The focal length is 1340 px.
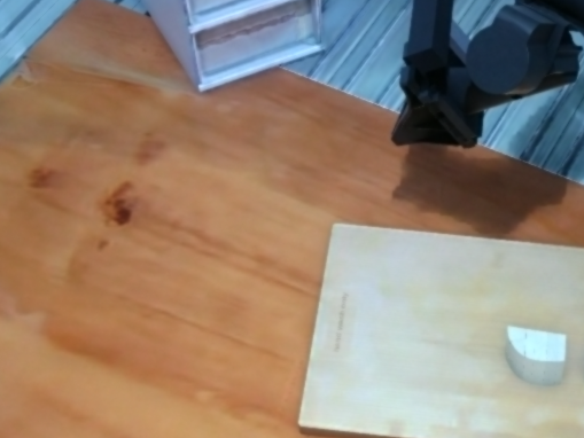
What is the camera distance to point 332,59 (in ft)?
5.162

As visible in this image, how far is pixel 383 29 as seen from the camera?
160.0cm

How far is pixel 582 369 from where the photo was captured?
1278mm

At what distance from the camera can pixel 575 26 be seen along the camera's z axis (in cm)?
114.0

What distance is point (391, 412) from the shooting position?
1260 mm

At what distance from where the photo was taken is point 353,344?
130.7cm

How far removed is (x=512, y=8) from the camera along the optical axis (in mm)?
1090

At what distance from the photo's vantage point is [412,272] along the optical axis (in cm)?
135.6

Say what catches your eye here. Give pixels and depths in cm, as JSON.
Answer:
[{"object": "wooden cutting board", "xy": [437, 333], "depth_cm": 131.1}]
